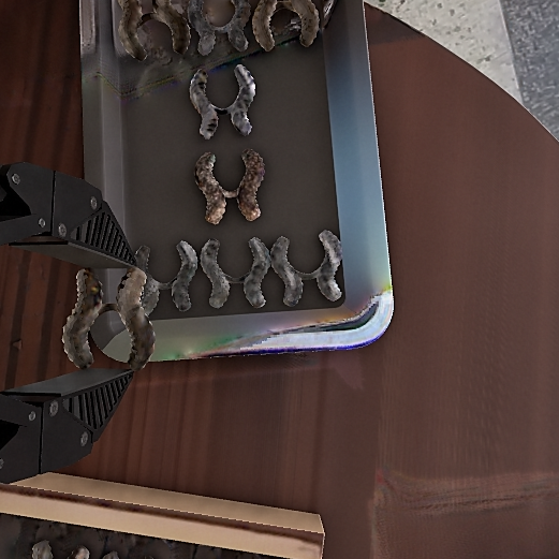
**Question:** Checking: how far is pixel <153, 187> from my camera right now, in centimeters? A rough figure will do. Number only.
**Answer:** 26

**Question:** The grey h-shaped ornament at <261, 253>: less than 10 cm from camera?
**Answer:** no

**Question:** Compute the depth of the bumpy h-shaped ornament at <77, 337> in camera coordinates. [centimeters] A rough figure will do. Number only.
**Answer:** 18

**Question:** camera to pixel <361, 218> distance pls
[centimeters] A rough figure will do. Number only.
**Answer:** 25

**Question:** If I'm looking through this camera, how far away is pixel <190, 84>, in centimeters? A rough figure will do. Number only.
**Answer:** 27

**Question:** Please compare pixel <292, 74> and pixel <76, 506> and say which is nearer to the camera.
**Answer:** pixel <76, 506>

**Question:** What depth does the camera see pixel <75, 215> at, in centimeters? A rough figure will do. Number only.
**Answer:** 14

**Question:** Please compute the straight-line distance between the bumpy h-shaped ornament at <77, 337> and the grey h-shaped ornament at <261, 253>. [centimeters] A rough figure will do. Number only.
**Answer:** 13

